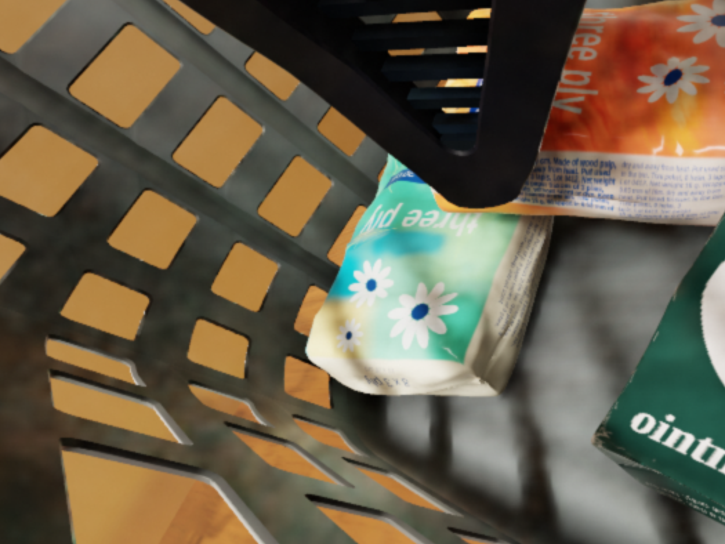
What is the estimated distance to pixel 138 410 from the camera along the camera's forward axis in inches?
12.13

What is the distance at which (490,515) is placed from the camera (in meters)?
0.093

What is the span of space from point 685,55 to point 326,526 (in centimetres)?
10.8

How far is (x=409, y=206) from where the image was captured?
145 millimetres

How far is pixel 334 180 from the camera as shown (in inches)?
6.99

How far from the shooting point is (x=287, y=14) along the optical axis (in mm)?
72

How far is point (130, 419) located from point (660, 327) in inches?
11.31

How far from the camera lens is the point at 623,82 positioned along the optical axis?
0.100 meters

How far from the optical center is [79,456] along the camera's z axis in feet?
0.967

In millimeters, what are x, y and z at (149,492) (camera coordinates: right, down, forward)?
(-97, 117, 305)

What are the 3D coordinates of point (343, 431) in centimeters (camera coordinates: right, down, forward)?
(-0.2, 4.1, 13.4)

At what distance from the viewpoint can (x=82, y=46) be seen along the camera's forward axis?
158 mm

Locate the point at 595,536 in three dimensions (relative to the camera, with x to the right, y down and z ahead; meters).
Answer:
(0.041, 0.047, 0.079)

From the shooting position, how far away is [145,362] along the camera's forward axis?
0.121 metres

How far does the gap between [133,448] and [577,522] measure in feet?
0.233
